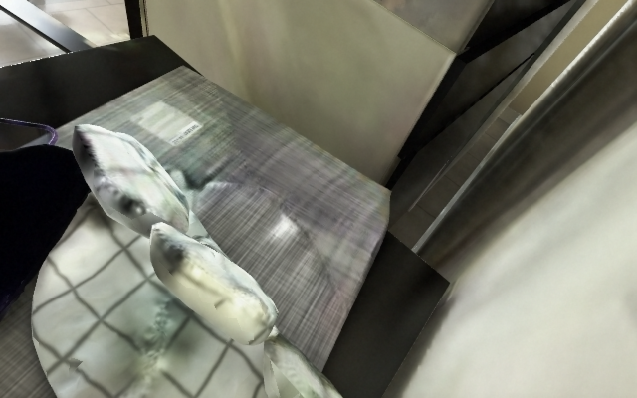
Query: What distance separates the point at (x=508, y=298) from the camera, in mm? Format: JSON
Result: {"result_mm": 236}
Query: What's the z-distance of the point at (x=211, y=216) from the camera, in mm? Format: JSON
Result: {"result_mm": 317}
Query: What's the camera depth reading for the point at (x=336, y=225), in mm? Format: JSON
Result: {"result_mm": 349}
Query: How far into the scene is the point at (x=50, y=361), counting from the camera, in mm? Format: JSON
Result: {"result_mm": 213}
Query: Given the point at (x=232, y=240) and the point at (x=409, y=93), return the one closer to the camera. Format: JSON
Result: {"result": "point at (x=232, y=240)"}
